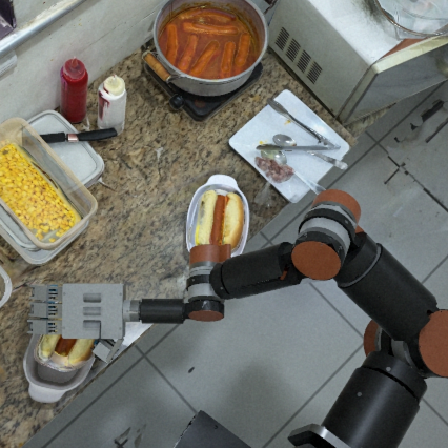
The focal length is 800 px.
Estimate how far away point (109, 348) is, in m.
1.463
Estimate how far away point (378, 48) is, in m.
1.928
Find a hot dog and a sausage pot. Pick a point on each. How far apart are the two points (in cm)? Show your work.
Hot dog: at (233, 232), depth ≈ 176.4 cm
Sausage pot: at (168, 11), depth ≈ 188.9 cm
Difference across the image ≈ 54.1 cm
Depth difference = 188.9 − 176.4 = 12.5 cm
Straight-line distance = √(difference across the image² + depth difference²) = √(54.1² + 12.5²) = 55.5 cm
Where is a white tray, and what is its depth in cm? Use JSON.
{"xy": [246, 145], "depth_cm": 193.0}
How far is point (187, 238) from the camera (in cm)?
178.2
